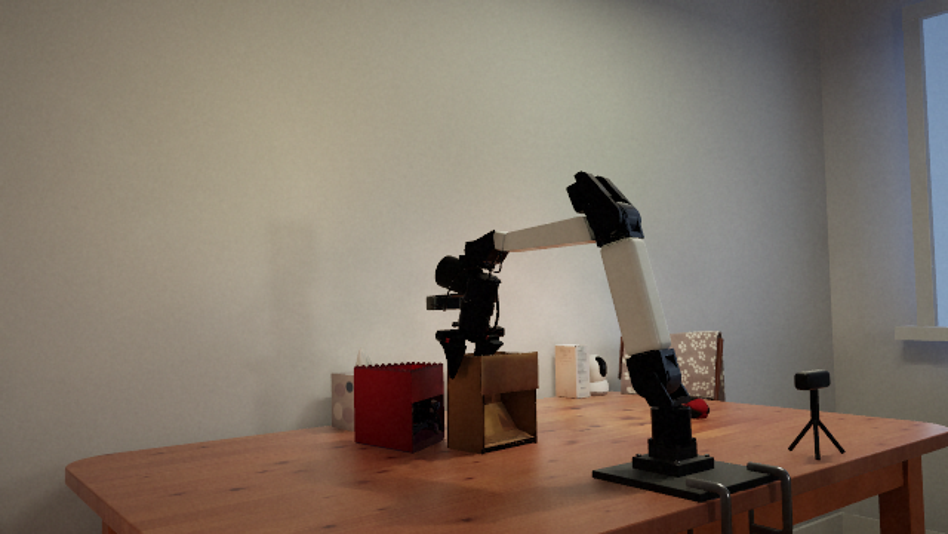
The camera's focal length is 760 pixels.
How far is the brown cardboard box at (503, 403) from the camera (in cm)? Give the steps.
Actual span ≈ 17.8 cm
Edges: (447, 403), (535, 403)
Apparent span = 535 - 447 = 88 px
Depth = focal length · actual span / apparent span = 760 · 17.8 / 88 = 153.7 cm
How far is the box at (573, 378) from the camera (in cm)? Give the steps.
Actual span ≈ 15.5 cm
Edges: (573, 344), (573, 399)
Apparent span = 399 - 344 = 55 px
Depth = focal length · actual span / apparent span = 760 · 15.5 / 55 = 214.2 cm
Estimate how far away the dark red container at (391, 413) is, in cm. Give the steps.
Actual span ≈ 18.1 cm
Edges: (354, 407), (444, 407)
Apparent span = 444 - 354 = 90 px
Depth = focal length · actual span / apparent span = 760 · 18.1 / 90 = 152.8 cm
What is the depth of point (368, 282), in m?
1.883
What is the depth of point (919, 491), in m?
1.558
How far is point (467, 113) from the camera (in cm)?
209.8
